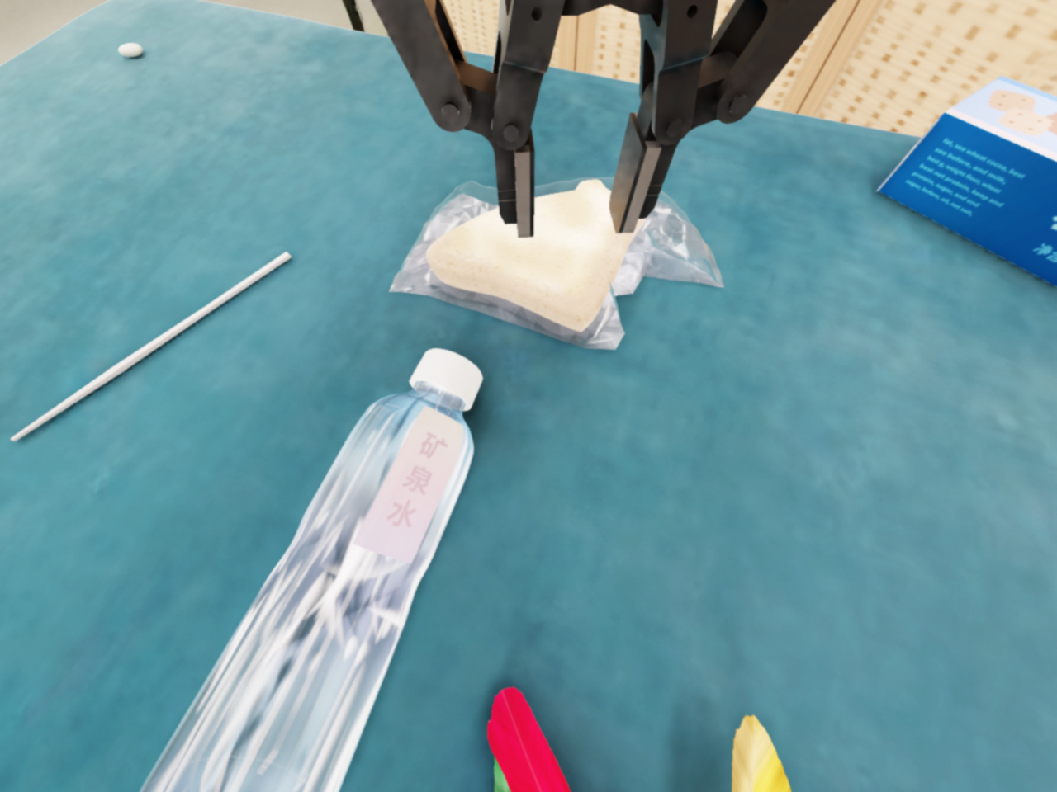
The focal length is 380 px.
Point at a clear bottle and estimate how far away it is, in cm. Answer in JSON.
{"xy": [324, 613], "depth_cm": 12.5}
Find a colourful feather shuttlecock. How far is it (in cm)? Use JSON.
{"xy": [527, 761], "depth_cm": 13.1}
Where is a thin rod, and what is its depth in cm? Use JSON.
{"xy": [88, 388], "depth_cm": 22.0}
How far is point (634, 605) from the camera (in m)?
0.168
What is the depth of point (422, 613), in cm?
17.1
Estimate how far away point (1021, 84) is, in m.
0.221
